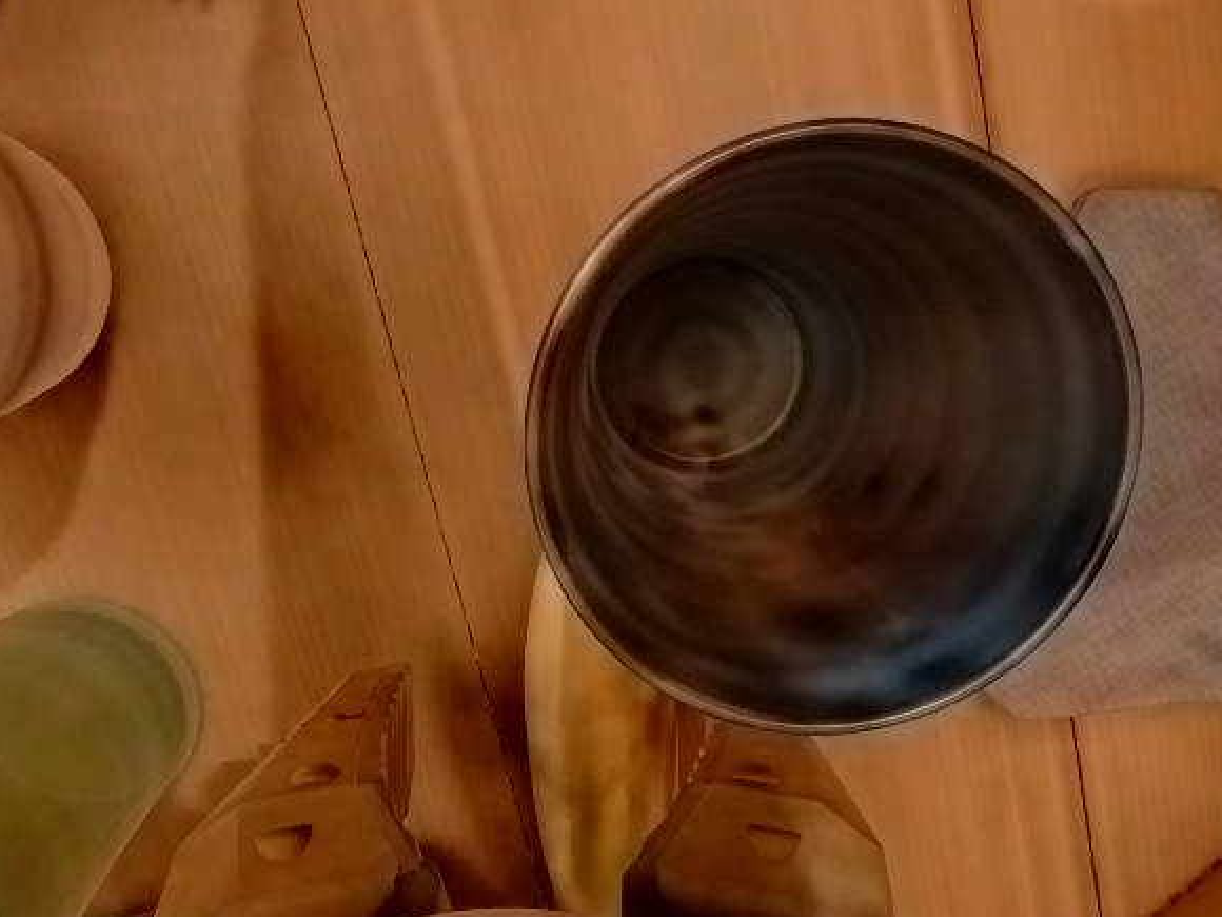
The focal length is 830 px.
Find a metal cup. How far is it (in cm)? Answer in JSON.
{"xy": [755, 355], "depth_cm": 19.5}
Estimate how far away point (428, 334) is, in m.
0.194
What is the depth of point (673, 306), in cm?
19.2
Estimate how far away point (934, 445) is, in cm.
14.0
